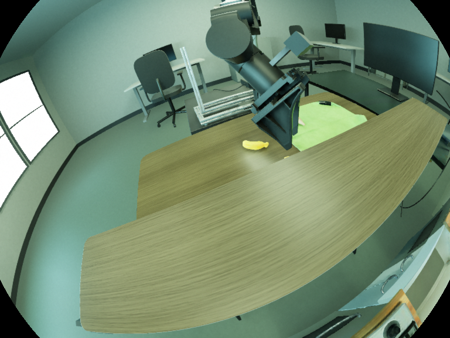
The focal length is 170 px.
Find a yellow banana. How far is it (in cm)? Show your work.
Location: (251, 145)
Opposite edges: (242, 144), (267, 146)
Size in the image = √((267 − 242)² + (146 − 144)²) = 25 px
Physical size ≈ 6.0 cm
Distance from the camera = focal length × physical size / size in the image = 170 × 6.0 / 25 = 40.8 cm
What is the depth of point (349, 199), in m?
0.133
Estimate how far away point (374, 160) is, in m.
0.154
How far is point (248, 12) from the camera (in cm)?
19.2
